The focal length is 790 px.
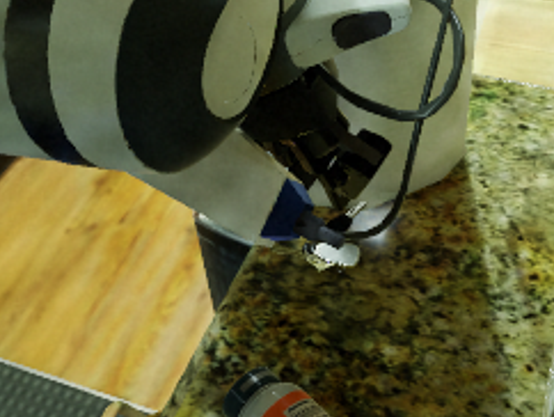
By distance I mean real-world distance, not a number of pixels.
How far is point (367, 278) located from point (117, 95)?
362 mm

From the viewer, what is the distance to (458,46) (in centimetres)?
39.7

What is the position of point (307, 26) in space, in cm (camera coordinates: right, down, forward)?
(1.5, -9.0, 38.8)

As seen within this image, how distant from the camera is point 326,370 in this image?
553 millimetres

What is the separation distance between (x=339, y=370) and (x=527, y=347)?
5.19 inches

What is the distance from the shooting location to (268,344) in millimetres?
571

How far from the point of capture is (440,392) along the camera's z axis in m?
0.534

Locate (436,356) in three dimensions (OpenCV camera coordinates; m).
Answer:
(0.111, 0.102, 0.553)

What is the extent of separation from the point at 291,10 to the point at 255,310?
272mm

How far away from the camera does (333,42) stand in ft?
1.327

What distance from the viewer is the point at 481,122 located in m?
0.712

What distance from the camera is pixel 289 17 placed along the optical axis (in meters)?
0.383

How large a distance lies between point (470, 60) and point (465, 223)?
130 millimetres

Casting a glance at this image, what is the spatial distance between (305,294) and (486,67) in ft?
1.465

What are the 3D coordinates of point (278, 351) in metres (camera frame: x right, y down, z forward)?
(0.001, 0.100, 0.566)

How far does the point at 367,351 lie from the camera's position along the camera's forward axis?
56.0cm

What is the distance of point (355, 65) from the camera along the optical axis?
558 millimetres

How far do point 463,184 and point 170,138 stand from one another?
41.8 cm
